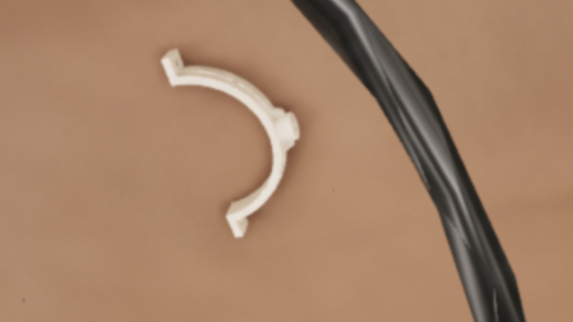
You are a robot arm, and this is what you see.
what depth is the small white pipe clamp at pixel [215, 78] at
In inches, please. Estimated at 21.6 in.
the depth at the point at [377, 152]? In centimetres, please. I'd say 57.5 cm.
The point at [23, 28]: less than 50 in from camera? Yes.
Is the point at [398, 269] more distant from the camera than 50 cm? Yes.
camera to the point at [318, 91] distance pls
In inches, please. It's 22.1 in away.
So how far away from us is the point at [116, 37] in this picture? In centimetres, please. Estimated at 56.8 cm.
